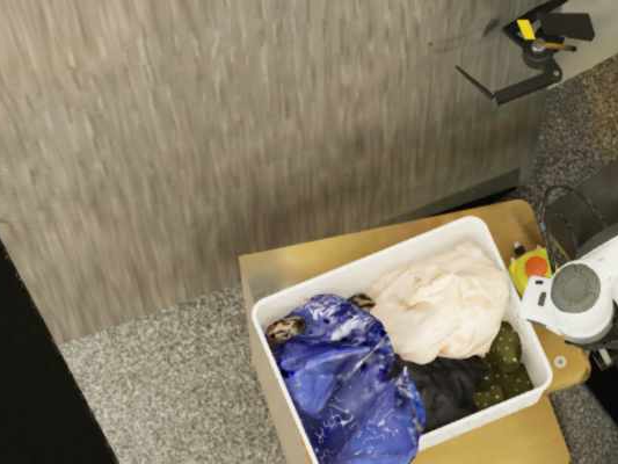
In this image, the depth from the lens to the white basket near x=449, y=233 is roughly 15 ft.
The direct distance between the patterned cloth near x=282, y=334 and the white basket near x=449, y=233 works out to 1 ft.
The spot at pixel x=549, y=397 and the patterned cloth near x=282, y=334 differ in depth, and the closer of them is the patterned cloth near x=282, y=334.
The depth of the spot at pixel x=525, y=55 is 14 ft.
